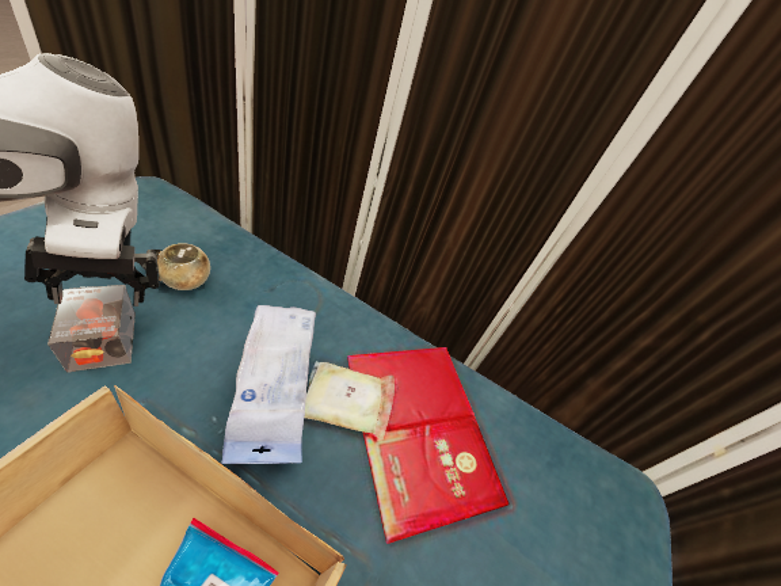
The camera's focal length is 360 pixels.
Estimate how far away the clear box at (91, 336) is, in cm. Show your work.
Real size ≈ 13.3 cm
Opposite edges: (85, 286), (96, 367)
Size in the image = √((96 − 85)² + (367 − 286)²) = 82 px
Distance from the camera = focal length × real size / size in the image = 360 × 13.3 / 82 = 58.4 cm
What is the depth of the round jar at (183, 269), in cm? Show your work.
Real size ≈ 9.3 cm
Opposite edges: (183, 243), (183, 289)
Size in the image = 289 − 243 = 46 px
Distance from the camera = focal length × real size / size in the image = 360 × 9.3 / 46 = 72.8 cm
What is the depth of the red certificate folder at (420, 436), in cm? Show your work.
Real size ≈ 31.0 cm
Opposite edges: (393, 351), (448, 524)
Size in the image = √((448 − 393)² + (524 − 351)²) = 182 px
Distance from the camera = focal length × real size / size in the image = 360 × 31.0 / 182 = 61.3 cm
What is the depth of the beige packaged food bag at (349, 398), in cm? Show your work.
Real size ≈ 9.8 cm
Opposite edges: (343, 427), (355, 371)
Size in the image = √((355 − 343)² + (427 − 371)²) = 57 px
Distance from the camera = focal length × real size / size in the image = 360 × 9.8 / 57 = 61.9 cm
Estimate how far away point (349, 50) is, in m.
0.85
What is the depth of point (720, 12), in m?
0.58
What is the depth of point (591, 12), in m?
0.64
